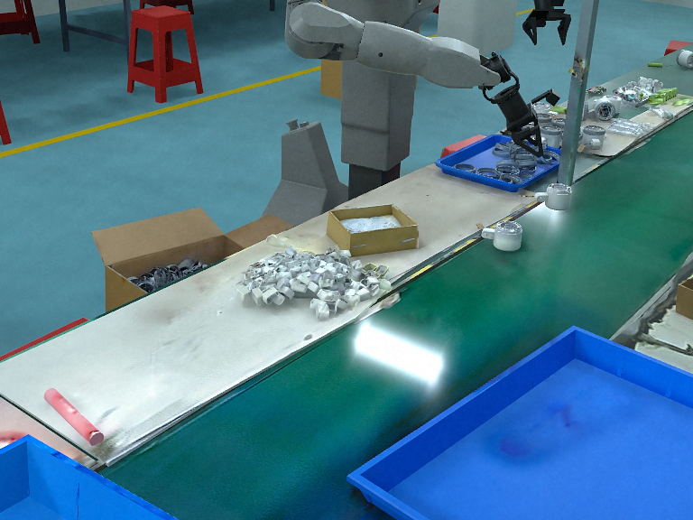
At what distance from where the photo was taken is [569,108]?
227.1 cm

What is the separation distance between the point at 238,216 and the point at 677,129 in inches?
71.65

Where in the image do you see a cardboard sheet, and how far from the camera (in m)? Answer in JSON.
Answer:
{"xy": [613, 147], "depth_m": 2.611}

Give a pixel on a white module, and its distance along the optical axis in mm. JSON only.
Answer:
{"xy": [557, 197], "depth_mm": 2204}

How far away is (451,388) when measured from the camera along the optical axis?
1.532 meters

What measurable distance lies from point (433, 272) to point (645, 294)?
418 millimetres

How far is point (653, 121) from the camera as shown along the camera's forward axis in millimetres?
2843

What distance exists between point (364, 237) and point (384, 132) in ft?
2.659

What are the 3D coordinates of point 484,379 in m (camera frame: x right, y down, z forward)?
(0.228, 0.198, 1.559)

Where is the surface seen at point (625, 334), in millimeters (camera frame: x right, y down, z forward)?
(500, 133, 1683)

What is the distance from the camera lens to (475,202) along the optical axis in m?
2.240

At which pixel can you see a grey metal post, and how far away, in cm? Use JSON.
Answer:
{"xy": [581, 63], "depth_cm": 221.3}

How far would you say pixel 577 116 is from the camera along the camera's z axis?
2.268 m

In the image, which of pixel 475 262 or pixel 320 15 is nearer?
pixel 475 262

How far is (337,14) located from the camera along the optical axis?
2.114 metres

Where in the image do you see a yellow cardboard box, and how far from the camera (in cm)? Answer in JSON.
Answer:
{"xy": [375, 242], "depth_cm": 195.3}

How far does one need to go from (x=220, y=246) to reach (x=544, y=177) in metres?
0.929

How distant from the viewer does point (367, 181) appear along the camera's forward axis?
280.1cm

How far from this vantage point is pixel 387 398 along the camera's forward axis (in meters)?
1.501

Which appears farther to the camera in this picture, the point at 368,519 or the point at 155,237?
the point at 155,237
